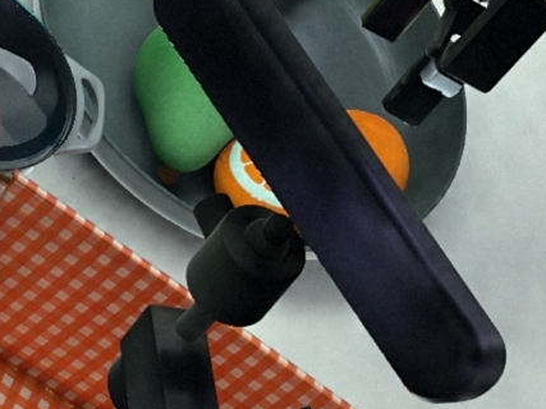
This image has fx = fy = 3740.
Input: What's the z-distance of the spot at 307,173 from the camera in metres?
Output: Around 1.23 m.
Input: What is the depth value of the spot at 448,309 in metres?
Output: Around 1.21 m.
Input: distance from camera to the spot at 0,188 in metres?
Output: Around 1.65 m.
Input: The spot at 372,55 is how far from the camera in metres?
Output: Around 2.01 m.
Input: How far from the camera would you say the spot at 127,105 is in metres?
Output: Around 1.90 m.
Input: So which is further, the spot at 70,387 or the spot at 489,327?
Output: The spot at 70,387.
